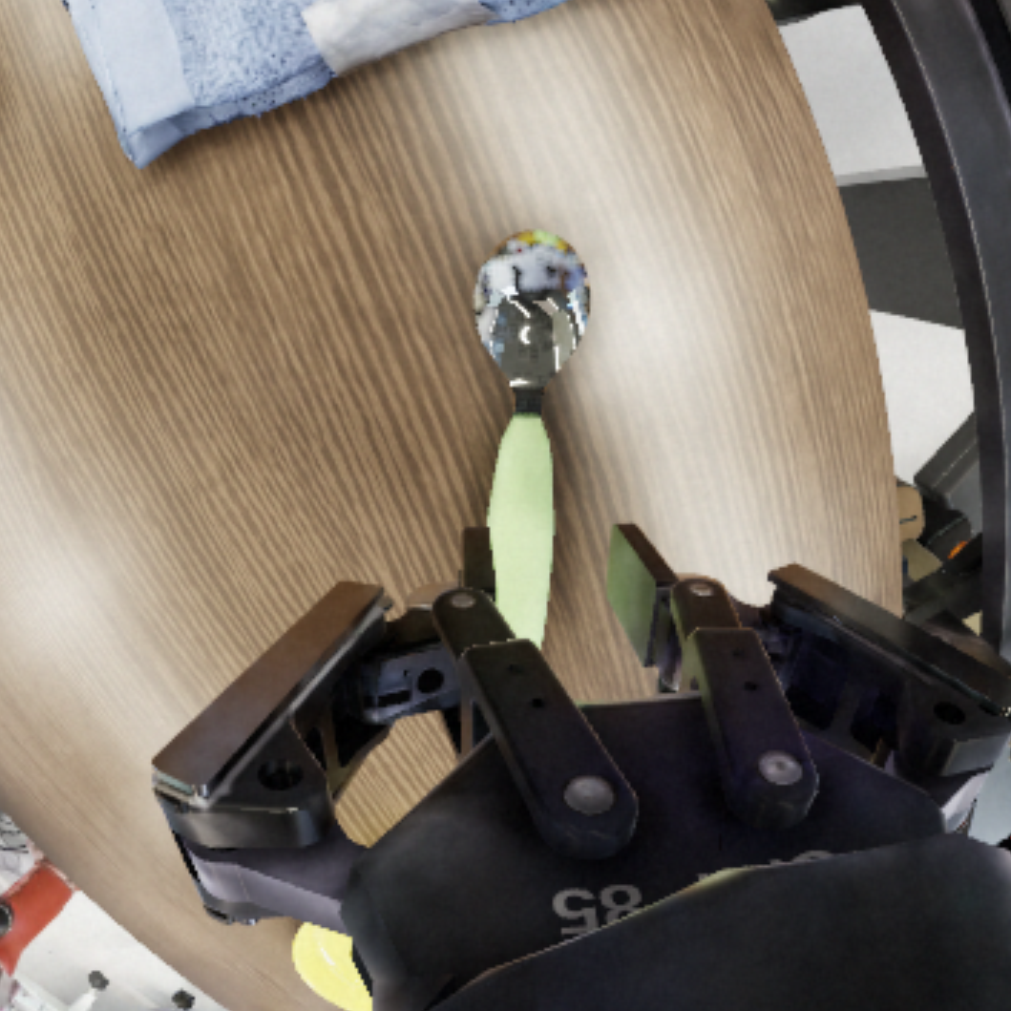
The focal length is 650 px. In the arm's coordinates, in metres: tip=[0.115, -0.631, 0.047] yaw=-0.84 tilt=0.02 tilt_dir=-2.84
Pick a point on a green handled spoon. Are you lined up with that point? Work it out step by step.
Green handled spoon: at (545, 270)
Going straight down, the gripper lands at: (538, 529)
Error right in the picture ~ 0.002 m
Error up in the picture ~ 0.074 m
Picture right, in the arm's axes = (cos(yaw), sin(yaw)) = (cos(-0.84), sin(-0.84)) = (0.667, -0.745)
Picture up, in the arm's axes = (-sin(yaw), cos(yaw)) = (0.745, 0.667)
Move = error right * picture right + error up * picture up = 0.002 * (0.667, -0.745) + 0.074 * (0.745, 0.667) = (0.056, 0.048) m
Target = tip + move = (0.115, -0.631) + (0.056, 0.048) = (0.171, -0.583) m
Length of the move = sqrt(0.056**2 + 0.048**2) = 0.074 m
Lined up (within 0.02 m)? 0.074 >= 0.02, so no
